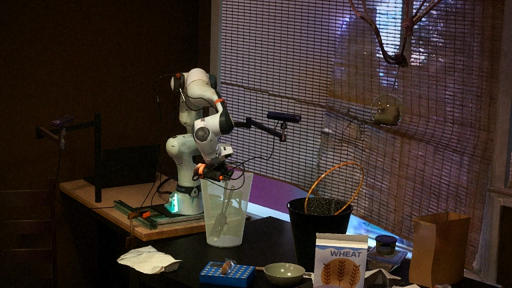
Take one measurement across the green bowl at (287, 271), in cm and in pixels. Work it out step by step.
Physical size: about 15.0 cm
Edge pixels: (265, 274), (303, 274)
Size in pixels = 303 - 265 = 38 px
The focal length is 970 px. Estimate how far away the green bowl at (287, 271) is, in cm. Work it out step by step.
Depth = focal length * physical size / size in pixels = 970 * 15.0 / 38 = 382.9 cm
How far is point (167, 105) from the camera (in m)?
5.812
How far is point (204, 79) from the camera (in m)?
4.359
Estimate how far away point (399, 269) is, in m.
4.095
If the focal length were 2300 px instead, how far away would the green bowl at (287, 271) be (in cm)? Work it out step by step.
Depth = focal length * physical size / size in pixels = 2300 * 15.0 / 38 = 907.9 cm
